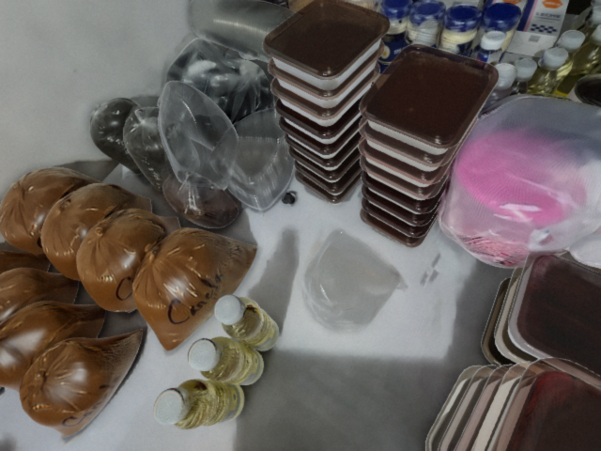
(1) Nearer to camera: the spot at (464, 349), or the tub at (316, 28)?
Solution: The tub at (316, 28)
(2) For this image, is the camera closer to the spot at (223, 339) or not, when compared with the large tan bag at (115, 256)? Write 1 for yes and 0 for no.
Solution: 1
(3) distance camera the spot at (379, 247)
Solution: 20.0 inches
